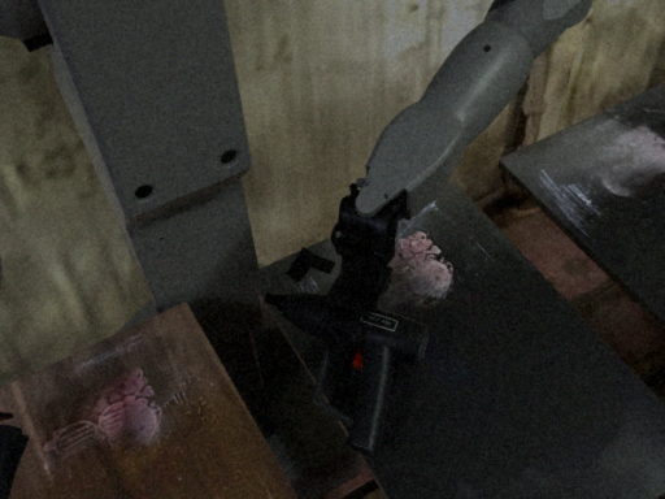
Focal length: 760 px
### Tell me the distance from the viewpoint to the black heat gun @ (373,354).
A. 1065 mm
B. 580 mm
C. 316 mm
A

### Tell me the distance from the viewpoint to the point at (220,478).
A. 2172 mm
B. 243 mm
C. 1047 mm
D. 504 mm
C

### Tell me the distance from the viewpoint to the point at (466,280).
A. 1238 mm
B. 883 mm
A

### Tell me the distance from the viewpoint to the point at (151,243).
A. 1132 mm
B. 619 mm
A

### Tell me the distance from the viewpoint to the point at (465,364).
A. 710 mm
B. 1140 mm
B

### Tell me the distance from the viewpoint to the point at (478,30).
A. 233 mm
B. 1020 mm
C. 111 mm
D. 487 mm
B

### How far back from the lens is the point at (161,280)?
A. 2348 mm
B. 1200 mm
B

